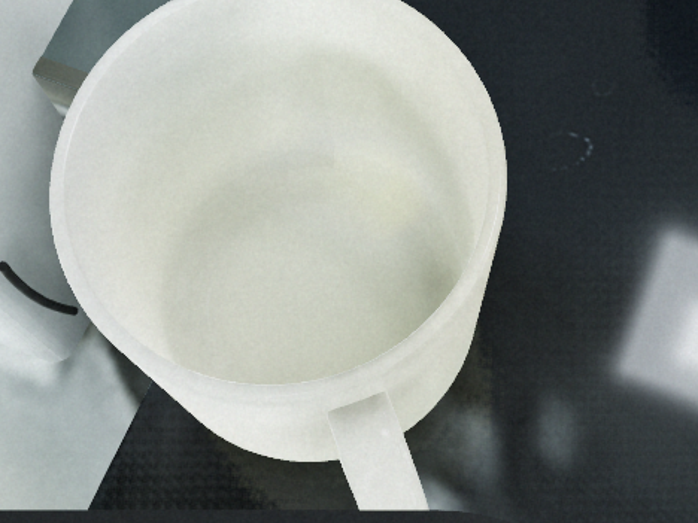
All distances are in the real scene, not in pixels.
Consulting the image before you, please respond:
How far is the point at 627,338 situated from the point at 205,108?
4.69 inches

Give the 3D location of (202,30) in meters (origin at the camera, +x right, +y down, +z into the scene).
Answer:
(-0.029, -0.046, 0.277)

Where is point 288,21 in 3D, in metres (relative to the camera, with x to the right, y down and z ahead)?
(-0.012, -0.049, 0.280)

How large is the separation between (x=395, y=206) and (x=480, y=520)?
30.4 centimetres

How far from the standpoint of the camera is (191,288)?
1.116 feet

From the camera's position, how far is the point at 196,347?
335 mm

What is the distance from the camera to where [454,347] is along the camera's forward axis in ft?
0.90

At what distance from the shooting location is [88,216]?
273mm

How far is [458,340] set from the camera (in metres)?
0.27

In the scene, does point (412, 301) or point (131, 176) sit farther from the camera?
point (412, 301)

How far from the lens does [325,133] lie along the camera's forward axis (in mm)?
329

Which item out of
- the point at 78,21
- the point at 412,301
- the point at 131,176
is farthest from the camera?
the point at 78,21

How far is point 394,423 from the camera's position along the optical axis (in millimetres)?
252

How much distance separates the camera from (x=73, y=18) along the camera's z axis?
0.99 meters

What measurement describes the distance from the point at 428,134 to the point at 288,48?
1.40 inches

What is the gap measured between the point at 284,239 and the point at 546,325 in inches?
2.73
